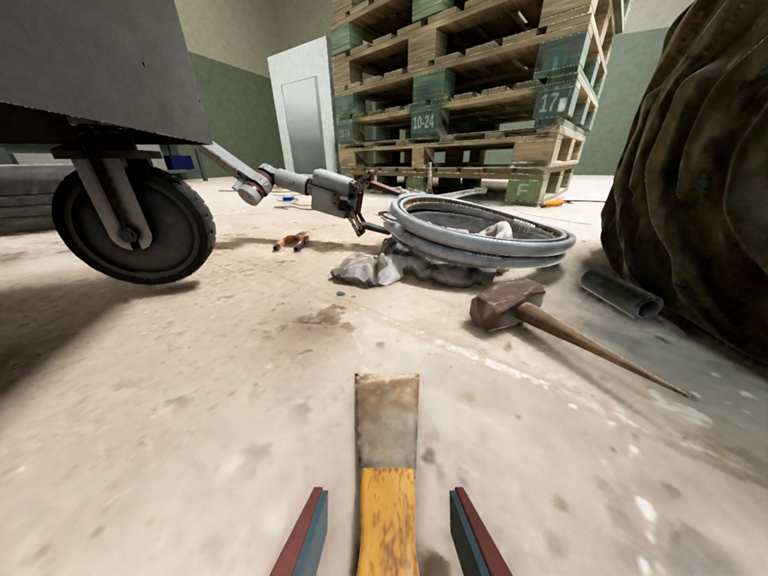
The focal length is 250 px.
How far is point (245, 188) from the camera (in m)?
0.541
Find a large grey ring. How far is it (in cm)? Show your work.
Position in the image: (432, 239)
Endpoints: (383, 213), (563, 259)
Size in pixels = √((563 - 383)² + (259 - 213)²) = 186 px
Physical size ≈ 30.2 cm
Distance = focal length × physical size / size in pixels = 250 × 30.2 / 186 = 40.6 cm
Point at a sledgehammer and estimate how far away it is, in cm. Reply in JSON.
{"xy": [516, 305], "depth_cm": 28.8}
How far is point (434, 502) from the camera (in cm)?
15.0
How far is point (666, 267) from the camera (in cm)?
31.0
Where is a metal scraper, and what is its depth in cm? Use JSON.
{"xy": [386, 522], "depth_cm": 13.0}
